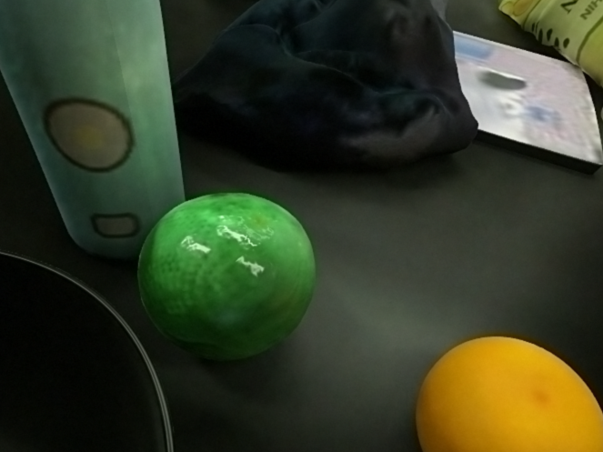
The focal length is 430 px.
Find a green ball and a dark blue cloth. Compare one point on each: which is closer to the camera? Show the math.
Green ball: pixel (192, 290), depth ≈ 16.7 cm
Dark blue cloth: pixel (323, 35), depth ≈ 29.7 cm
Depths: 16.7 < 29.7
Closer: green ball
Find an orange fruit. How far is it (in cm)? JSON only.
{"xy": [471, 436], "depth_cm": 16.2}
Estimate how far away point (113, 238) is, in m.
0.232
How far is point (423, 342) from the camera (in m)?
0.244
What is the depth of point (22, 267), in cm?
13.8
